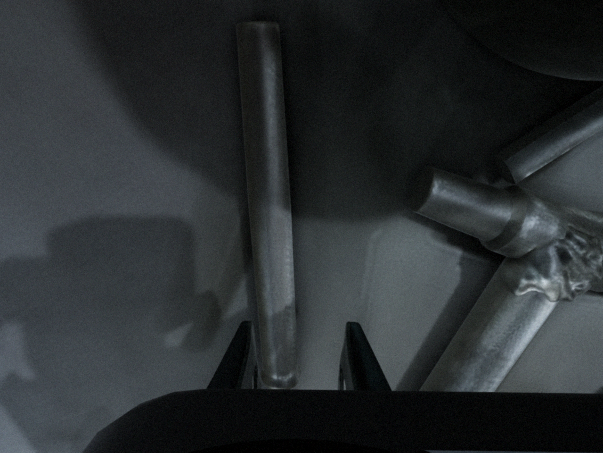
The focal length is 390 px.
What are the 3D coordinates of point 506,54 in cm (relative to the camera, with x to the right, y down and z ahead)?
(6.8, -5.7, 13.0)

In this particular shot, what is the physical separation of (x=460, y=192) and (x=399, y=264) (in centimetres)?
4.3

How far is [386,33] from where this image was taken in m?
0.131

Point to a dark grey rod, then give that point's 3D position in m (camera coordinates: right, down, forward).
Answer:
[590, 121], at (0.100, -0.037, 0.137)

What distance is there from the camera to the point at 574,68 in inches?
4.55

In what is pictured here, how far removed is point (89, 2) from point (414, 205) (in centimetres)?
12.3

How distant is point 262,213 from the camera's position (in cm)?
13.4

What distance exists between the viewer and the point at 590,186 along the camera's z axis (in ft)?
0.517

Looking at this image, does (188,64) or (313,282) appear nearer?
(188,64)

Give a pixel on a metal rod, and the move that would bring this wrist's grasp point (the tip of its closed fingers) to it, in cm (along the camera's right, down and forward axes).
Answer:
(275,178), offset (-0.7, -5.1, 0.6)

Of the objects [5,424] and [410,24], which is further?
[5,424]

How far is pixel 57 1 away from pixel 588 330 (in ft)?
0.814

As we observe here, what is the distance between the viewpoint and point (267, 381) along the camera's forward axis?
0.526 feet

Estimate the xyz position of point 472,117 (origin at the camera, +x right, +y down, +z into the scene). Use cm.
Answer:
(6.2, -4.0, 14.3)

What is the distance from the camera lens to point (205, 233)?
0.151 metres

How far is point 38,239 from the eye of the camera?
0.480 feet

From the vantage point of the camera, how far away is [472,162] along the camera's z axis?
15.0 centimetres

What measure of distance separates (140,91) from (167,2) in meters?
0.029

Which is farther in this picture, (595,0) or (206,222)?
(206,222)
